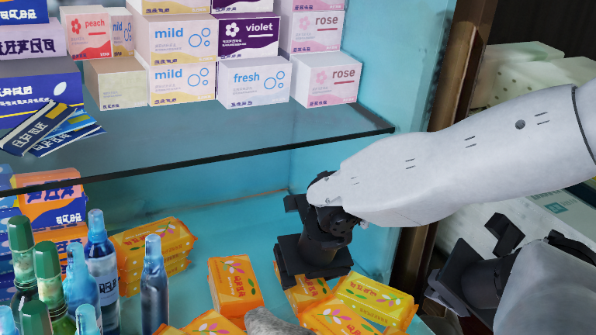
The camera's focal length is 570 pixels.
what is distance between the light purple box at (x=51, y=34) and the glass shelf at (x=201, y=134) 23.9 centimetres.
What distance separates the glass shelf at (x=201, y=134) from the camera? 76.3 centimetres.
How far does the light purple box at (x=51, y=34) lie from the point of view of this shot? 75.9 centimetres.
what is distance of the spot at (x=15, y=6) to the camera 74.9 centimetres.
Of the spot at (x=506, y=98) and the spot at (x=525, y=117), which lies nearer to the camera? The spot at (x=525, y=117).
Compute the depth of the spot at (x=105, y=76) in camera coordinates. 77.5 centimetres.
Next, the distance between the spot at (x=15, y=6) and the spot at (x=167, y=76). 21.1 centimetres.
